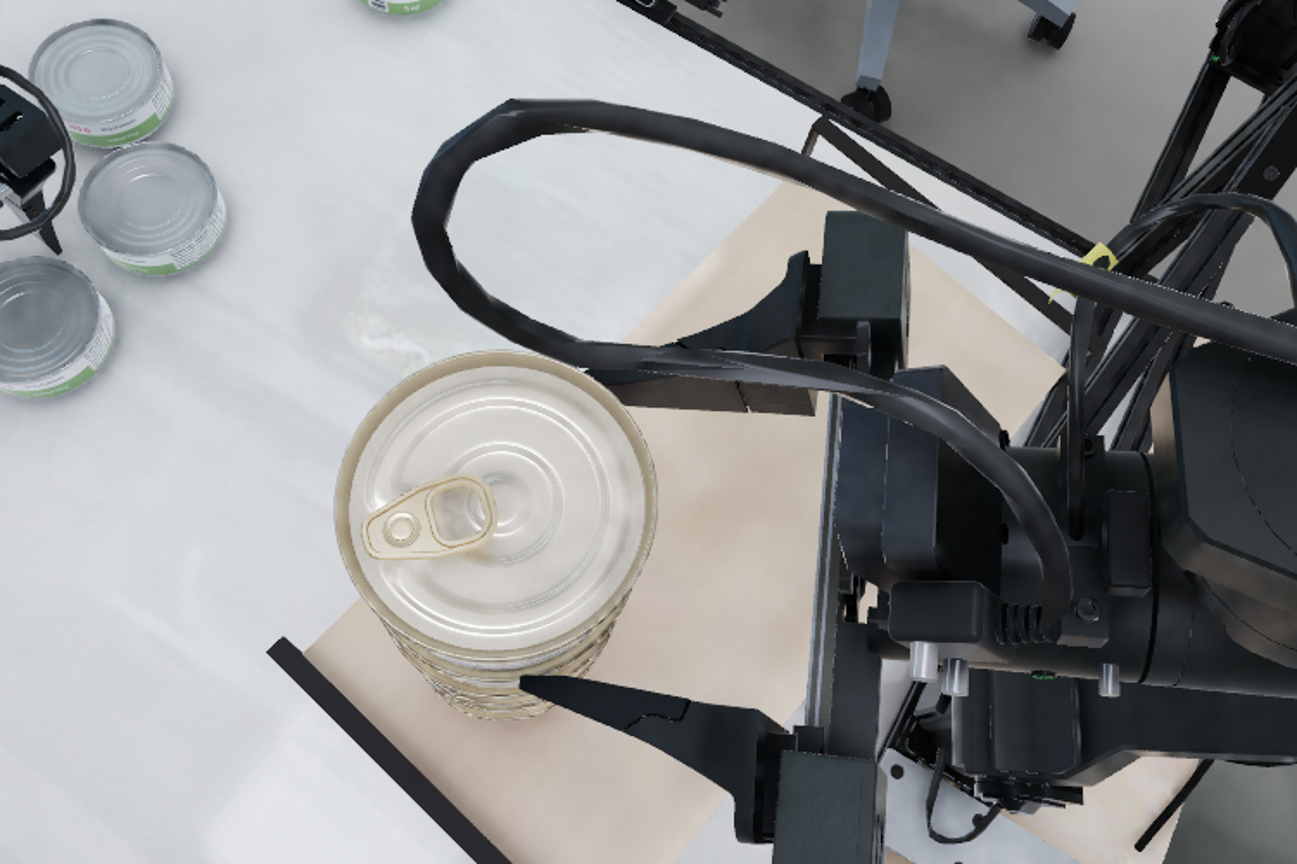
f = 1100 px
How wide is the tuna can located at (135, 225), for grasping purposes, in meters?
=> The width of the tuna can located at (135, 225) is 0.091 m.
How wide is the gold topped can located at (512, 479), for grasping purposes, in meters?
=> The true width of the gold topped can located at (512, 479) is 0.086 m.
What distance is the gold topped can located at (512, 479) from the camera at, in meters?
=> The distance from the camera to the gold topped can located at (512, 479) is 0.302 m.
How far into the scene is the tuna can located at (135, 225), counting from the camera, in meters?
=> The range from the camera to the tuna can located at (135, 225) is 0.711 m.
